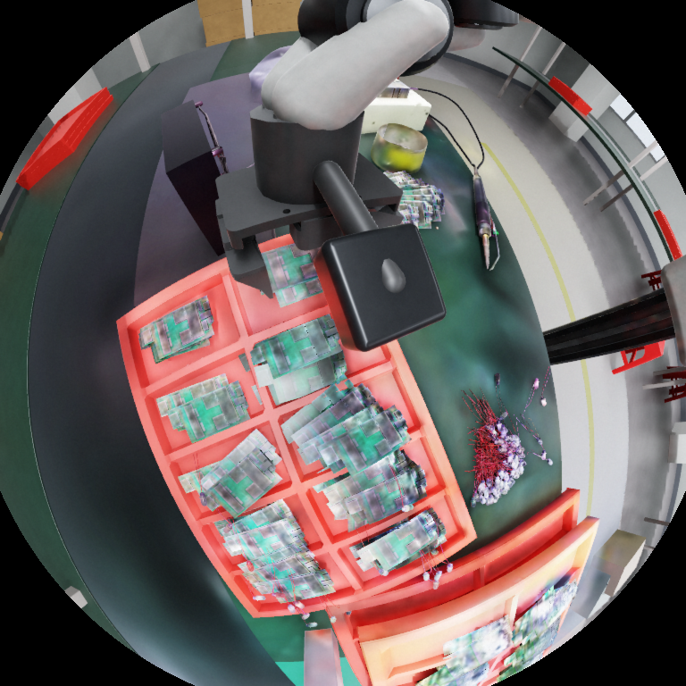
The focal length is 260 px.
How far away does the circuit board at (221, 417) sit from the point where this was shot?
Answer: 21.2 cm
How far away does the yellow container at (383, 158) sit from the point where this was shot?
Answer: 30.1 cm
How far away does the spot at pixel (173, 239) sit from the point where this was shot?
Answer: 24.5 cm
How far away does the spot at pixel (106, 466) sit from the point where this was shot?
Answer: 20.7 cm
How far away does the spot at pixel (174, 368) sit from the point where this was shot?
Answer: 21.7 cm
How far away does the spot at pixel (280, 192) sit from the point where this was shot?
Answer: 11.1 cm
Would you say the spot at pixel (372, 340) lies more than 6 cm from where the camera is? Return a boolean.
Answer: true
